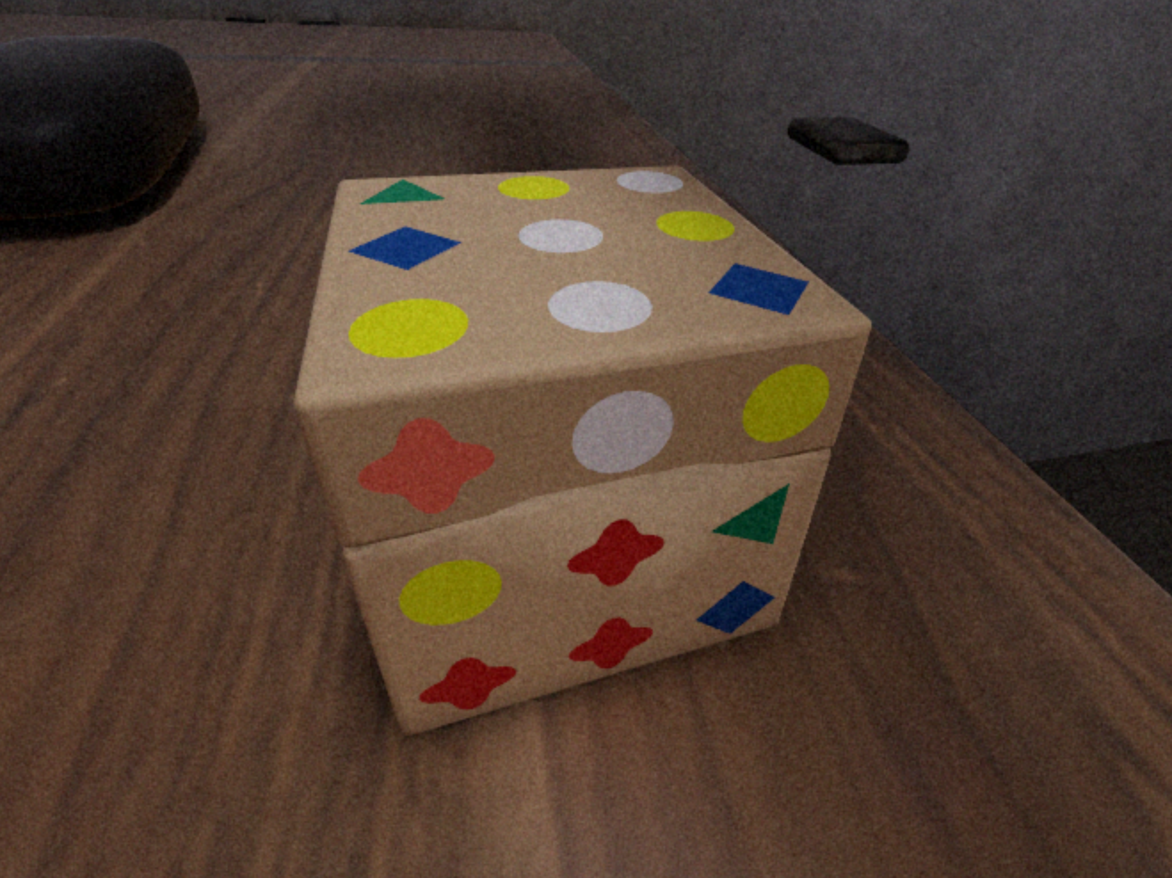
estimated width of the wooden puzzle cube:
5 cm.
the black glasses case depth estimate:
18 cm.
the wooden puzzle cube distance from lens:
6 cm.
